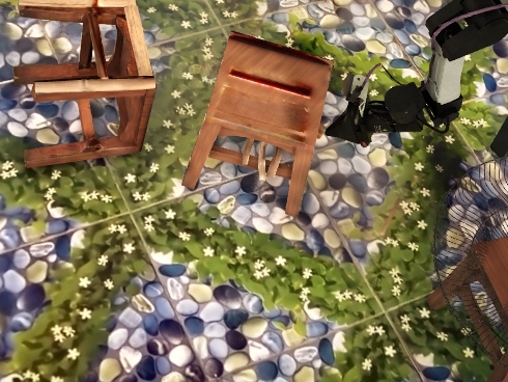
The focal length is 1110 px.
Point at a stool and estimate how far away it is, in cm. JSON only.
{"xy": [251, 74], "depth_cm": 223.6}
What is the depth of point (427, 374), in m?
2.179
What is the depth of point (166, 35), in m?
2.590
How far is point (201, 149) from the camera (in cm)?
224.1
